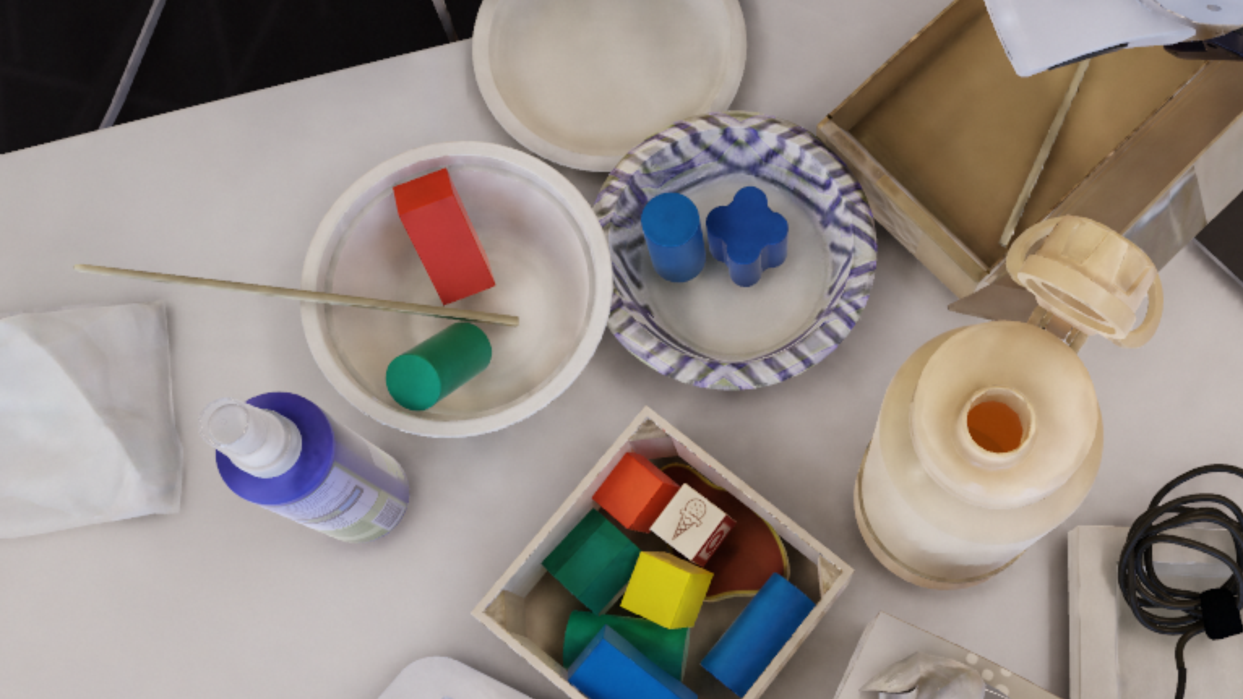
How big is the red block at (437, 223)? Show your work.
Physical size ≈ 6.5 cm
Edges: (416, 178), (470, 295)
Size in the image = √((470 − 416)² + (295 − 178)²) = 129 px
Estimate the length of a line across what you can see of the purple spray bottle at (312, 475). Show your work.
Physical size ≈ 4.8 cm
Edges: (288, 517), (344, 424)
Size in the image = √((344 − 288)² + (517 − 424)²) = 109 px
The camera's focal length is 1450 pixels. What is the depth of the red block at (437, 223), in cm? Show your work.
Distance = focal length × physical size ÷ size in the image = 1450 × 6.5 ÷ 129 = 73.1 cm
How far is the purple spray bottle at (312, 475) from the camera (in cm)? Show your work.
Distance = focal length × physical size ÷ size in the image = 1450 × 4.8 ÷ 109 = 63.9 cm
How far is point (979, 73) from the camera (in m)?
0.818
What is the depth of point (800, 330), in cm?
77.7
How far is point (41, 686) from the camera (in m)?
0.732
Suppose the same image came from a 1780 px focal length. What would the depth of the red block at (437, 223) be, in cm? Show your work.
Distance = focal length × physical size ÷ size in the image = 1780 × 6.5 ÷ 129 = 89.7 cm
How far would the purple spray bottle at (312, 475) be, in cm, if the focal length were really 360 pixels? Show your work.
Distance = focal length × physical size ÷ size in the image = 360 × 4.8 ÷ 109 = 15.9 cm
